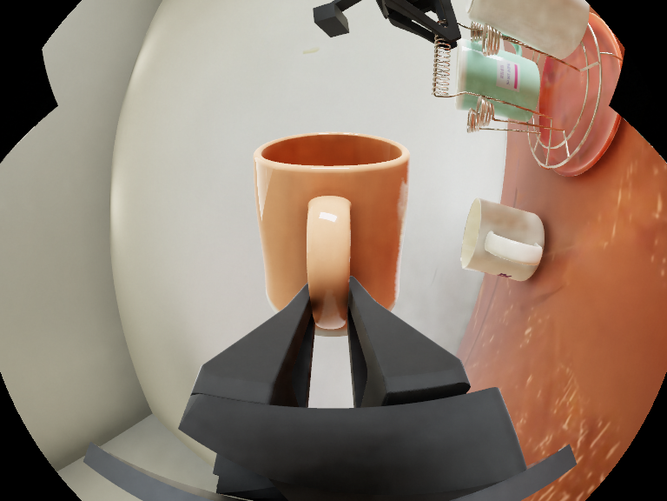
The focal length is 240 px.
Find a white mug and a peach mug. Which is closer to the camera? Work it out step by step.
White mug: pixel (521, 249), depth ≈ 18.0 cm
Peach mug: pixel (312, 191), depth ≈ 9.4 cm
Compare the depths: 9.4 < 18.0
Closer to the camera: peach mug
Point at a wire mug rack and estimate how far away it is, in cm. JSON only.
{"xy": [576, 118], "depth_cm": 13.1}
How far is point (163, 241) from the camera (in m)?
0.82
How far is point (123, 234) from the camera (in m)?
1.01
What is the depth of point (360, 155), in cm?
15.7
